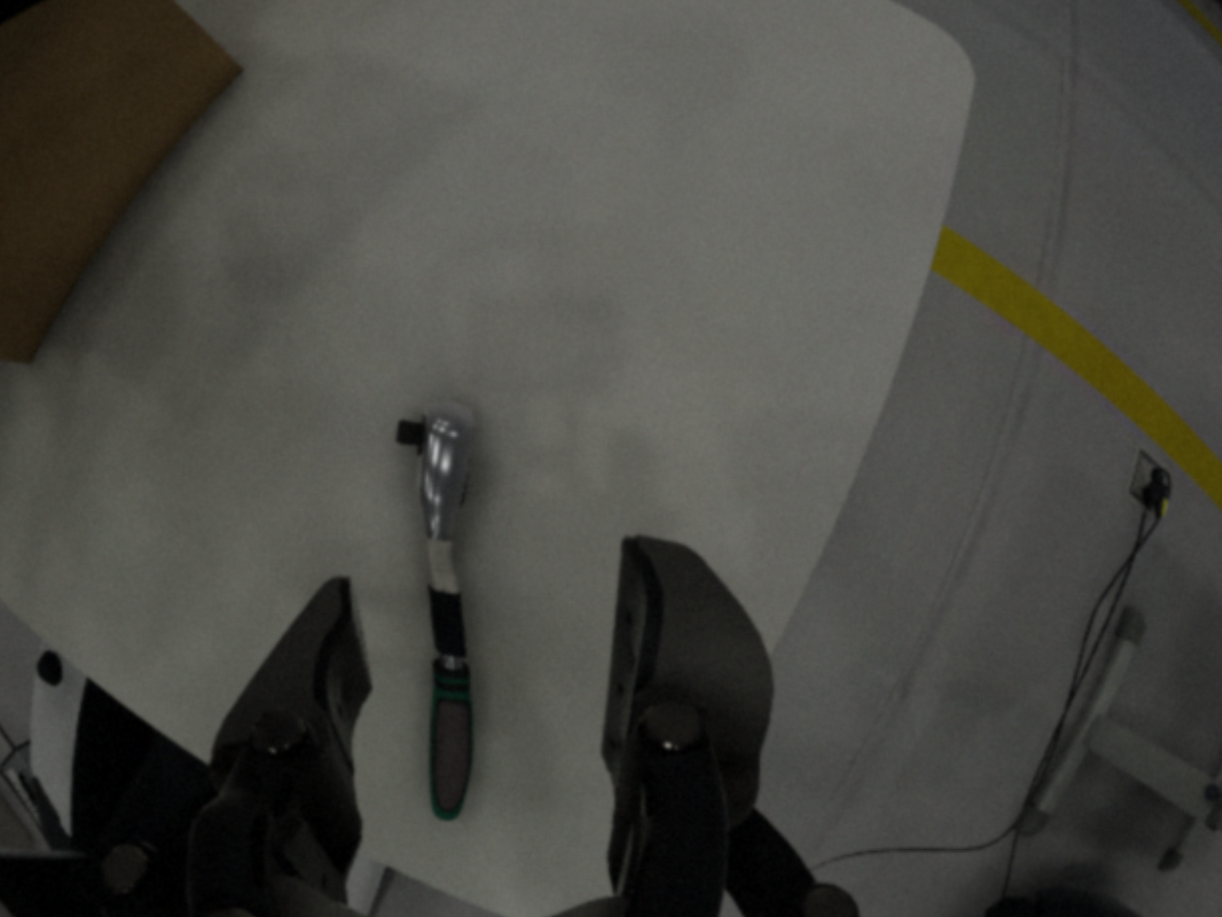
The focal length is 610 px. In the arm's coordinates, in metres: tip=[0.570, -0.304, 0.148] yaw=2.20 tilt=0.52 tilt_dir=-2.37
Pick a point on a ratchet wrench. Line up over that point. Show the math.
Ratchet wrench: pixel (449, 443)
Going straight down, the gripper lands at: (548, 521)
Gap right in the picture ~ -0.038 m
Gap up in the picture ~ 0.035 m
Picture right, in the arm's axes = (cos(yaw), sin(yaw)) = (cos(2.20), sin(2.20)) = (-0.589, 0.808)
Picture up, in the arm's axes = (-sin(yaw), cos(yaw)) = (-0.808, -0.589)
Move = gap right * picture right + gap up * picture up = -0.038 * (-0.589, 0.808) + 0.035 * (-0.808, -0.589) = (-0.006, -0.051) m
New position = tip + move = (0.570, -0.304) + (-0.006, -0.051) = (0.564, -0.355) m
Distance to move = sqrt((-0.006)**2 + (-0.051)**2) = 0.051 m
Lined up to begin with (within 0.02 m)? 0.051 >= 0.02, so no
